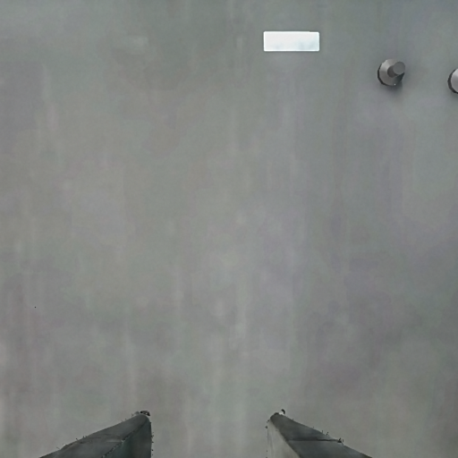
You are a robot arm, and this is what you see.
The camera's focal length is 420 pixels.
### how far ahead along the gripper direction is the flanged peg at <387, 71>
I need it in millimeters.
I'd say 36 millimeters.

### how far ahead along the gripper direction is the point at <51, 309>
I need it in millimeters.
I'd say 41 millimeters.

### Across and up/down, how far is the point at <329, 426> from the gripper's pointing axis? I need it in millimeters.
To line the gripper up with the point at <329, 426> in its own frame, it should move 44 millimeters right and 26 millimeters down.

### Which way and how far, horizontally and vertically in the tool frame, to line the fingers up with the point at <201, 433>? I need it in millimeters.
In the end effector's frame, pointing the fingers straight at the point at <201, 433> calls for a shift of 5 millimeters left and 28 millimeters down.

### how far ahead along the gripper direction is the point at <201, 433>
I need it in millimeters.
I'd say 43 millimeters.

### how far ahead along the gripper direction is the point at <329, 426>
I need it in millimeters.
I'd say 43 millimeters.

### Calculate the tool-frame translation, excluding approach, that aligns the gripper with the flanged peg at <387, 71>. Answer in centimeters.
Move the gripper 5.6 centimeters right and 10.3 centimeters up.

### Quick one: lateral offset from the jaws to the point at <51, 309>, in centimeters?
Looks like 5.9 centimeters left.

